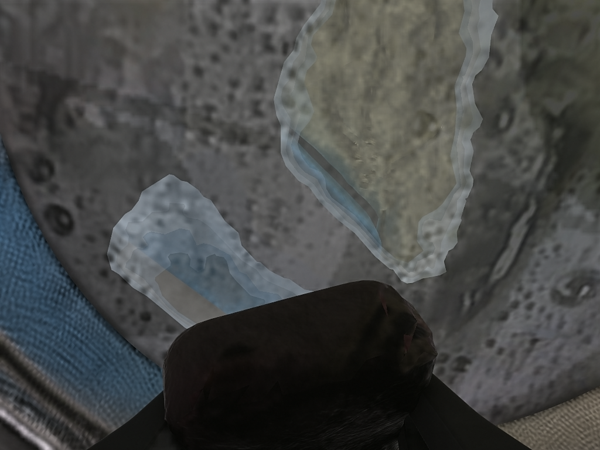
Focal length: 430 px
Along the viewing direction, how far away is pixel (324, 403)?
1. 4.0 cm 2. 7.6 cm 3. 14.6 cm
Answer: 2
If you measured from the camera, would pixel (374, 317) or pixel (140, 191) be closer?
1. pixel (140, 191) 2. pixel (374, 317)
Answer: 2
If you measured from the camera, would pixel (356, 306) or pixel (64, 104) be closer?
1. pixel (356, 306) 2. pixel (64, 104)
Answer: 1
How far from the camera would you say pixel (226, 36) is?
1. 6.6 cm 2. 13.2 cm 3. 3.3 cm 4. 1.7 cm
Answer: 2
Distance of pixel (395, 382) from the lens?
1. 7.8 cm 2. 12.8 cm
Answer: 1
